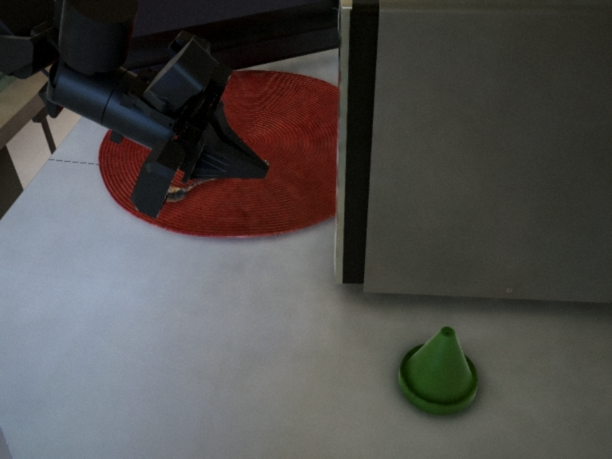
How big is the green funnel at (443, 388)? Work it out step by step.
True size ≈ 6.8 cm
Edges: (418, 345), (457, 412)
Size in pixels = √((457 - 418)² + (412 - 345)²) = 78 px
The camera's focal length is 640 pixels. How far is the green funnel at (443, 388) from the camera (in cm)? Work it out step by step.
Depth = focal length × true size / size in pixels = 640 × 6.8 / 78 = 55.8 cm
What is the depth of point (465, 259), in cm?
57.7
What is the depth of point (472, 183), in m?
0.520
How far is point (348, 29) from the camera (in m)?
0.444
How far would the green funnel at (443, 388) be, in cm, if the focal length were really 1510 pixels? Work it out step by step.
Depth = focal length × true size / size in pixels = 1510 × 6.8 / 78 = 131.6 cm
